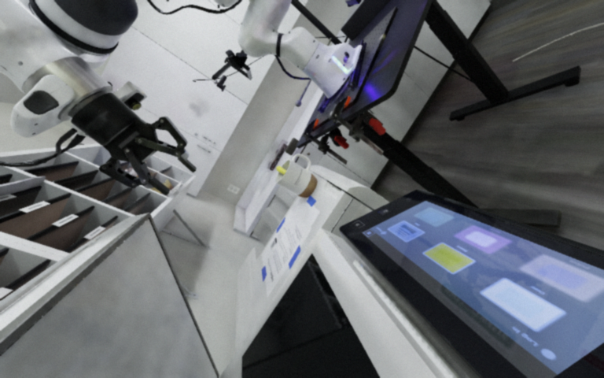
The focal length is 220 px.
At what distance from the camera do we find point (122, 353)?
0.276 meters

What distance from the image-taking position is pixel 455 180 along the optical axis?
140.2 cm

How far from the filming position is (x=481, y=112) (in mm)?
1484

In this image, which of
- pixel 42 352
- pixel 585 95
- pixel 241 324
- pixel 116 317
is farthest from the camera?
pixel 585 95

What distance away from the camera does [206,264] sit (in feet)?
3.869

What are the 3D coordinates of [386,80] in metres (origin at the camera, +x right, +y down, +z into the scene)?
(0.228, -0.291, 0.583)

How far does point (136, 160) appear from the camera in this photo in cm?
37.5

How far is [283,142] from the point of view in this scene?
2.128 m

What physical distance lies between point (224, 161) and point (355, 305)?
6.781 feet

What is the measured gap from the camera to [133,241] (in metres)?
0.352

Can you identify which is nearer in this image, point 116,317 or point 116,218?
point 116,317

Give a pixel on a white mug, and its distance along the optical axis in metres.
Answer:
(296, 181), 0.667 metres

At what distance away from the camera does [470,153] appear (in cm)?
140.7

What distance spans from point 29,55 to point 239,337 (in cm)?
71.3

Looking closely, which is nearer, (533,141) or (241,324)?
(241,324)

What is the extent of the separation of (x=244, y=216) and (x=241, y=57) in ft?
4.760

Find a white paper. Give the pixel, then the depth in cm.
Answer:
[303, 213], 67.8 cm

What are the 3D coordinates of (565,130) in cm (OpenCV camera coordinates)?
(128.2, -28.5, 105.4)

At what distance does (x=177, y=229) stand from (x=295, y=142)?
1017mm
